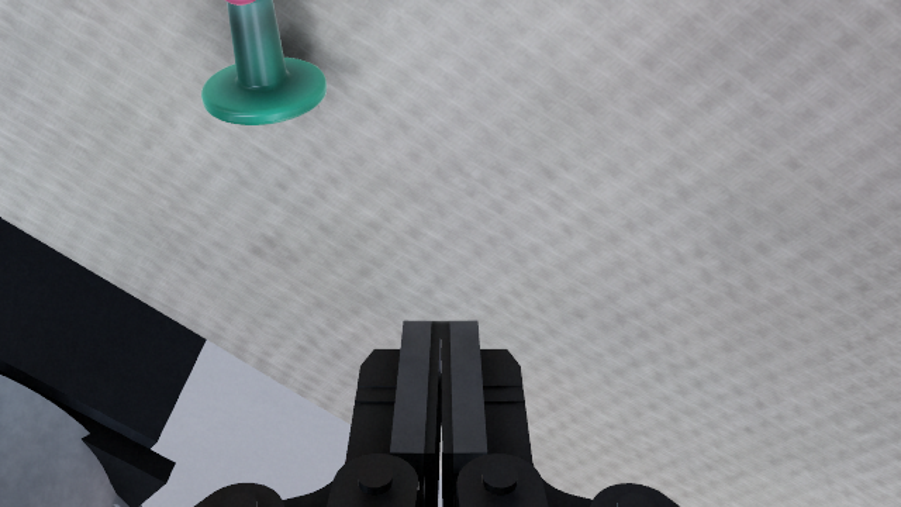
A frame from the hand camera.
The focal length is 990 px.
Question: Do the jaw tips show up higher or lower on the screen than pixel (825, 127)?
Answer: lower

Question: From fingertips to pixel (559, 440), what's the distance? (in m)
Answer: 0.258 m

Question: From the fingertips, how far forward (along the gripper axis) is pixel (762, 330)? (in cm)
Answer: 14.8 cm

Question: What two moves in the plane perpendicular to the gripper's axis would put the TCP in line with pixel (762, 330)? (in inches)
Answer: right 4.4 in, down 3.6 in

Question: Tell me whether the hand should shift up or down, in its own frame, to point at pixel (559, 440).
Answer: down

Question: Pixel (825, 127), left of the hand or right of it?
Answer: right

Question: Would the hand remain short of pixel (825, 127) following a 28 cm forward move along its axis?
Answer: no

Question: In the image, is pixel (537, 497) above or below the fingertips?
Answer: below

